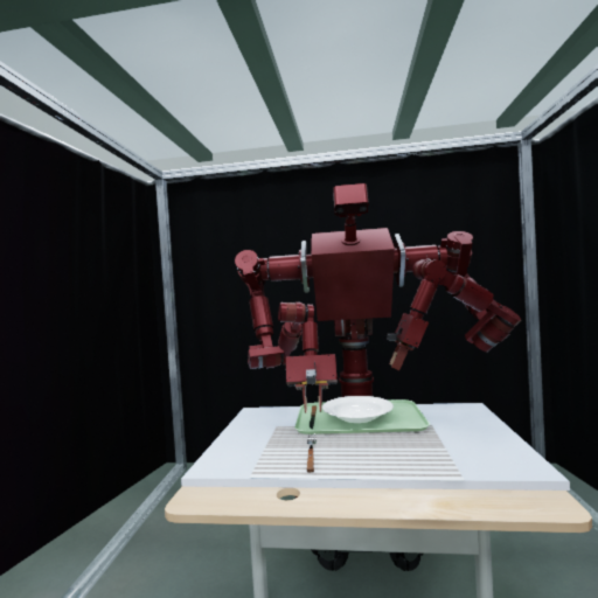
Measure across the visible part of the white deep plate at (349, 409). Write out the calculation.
True size ≈ 20.6 cm
Edge pixels: (322, 409), (392, 409)
Size in the image = 392 - 322 = 70 px
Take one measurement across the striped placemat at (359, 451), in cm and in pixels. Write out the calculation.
True size ≈ 44.9 cm
Edge pixels: (264, 450), (448, 453)
Size in the image = √((448 - 264)² + (453 - 450)²) = 184 px
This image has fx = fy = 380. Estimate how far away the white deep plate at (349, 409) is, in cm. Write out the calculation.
Distance from the camera = focal length × true size / size in the image = 380 × 20.6 / 70 = 111.8 cm
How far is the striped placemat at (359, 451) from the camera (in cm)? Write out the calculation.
Distance from the camera = focal length × true size / size in the image = 380 × 44.9 / 184 = 92.7 cm
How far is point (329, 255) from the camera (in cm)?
131.3
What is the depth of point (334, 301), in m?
1.43
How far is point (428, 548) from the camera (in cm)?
115.4
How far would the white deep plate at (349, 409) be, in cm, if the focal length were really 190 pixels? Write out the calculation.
Distance from the camera = focal length × true size / size in the image = 190 × 20.6 / 70 = 55.9 cm
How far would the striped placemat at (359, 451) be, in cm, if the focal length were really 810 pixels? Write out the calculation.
Distance from the camera = focal length × true size / size in the image = 810 × 44.9 / 184 = 197.7 cm
